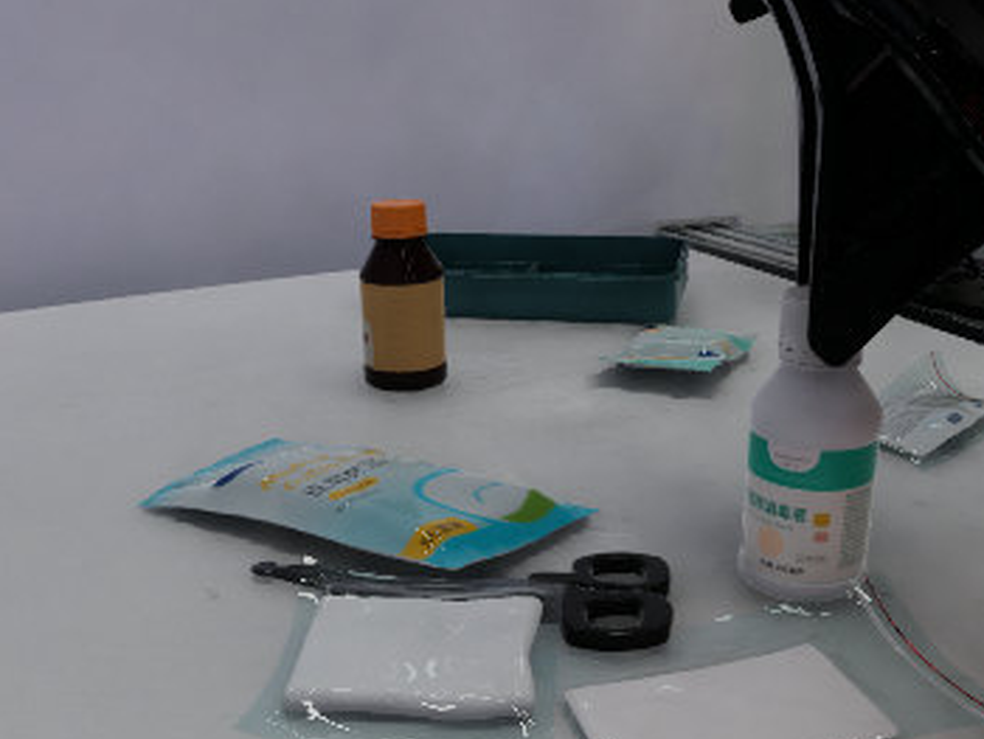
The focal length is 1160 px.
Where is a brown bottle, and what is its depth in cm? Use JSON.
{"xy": [392, 307], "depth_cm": 59.2}
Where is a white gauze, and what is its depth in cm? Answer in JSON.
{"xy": [664, 717], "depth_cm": 29.9}
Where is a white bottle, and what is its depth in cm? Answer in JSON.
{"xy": [816, 422], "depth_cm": 34.1}
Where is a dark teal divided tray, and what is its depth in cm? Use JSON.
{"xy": [588, 293], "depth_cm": 71.8}
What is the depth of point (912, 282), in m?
0.303
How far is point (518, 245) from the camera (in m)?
0.875
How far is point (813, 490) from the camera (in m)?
0.347
